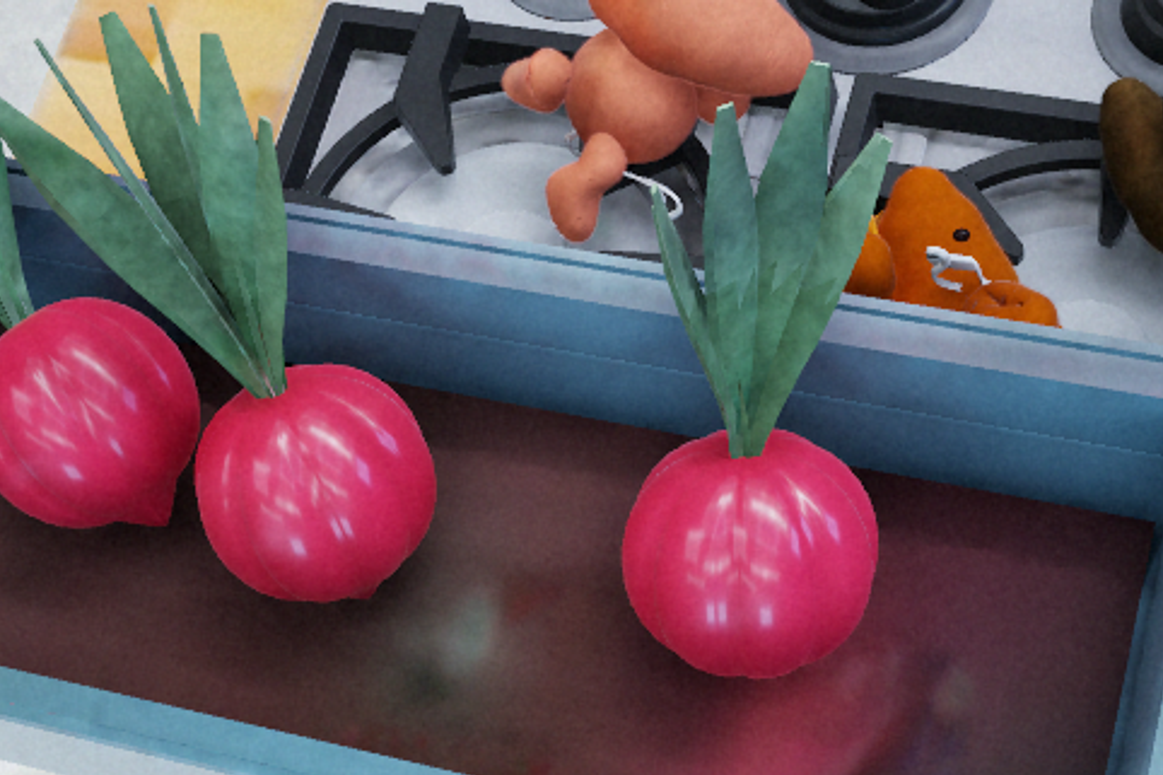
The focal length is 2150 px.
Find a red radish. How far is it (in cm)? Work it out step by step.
Location: (341, 522)
Endpoints: (115, 94), (376, 590)
Apparent span = sqrt((376 - 115)**2 + (590 - 94)**2) = 560 px
Actual span ~ 9.1 cm
Distance from the camera = focal length * actual span / apparent span = 2150 * 9.1 / 560 = 34.9 cm
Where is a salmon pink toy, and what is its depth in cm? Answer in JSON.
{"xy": [650, 71], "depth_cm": 49.6}
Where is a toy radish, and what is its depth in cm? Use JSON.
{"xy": [112, 394], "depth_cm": 36.6}
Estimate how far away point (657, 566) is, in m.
0.34
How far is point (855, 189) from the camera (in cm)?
30.8
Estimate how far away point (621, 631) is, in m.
0.37
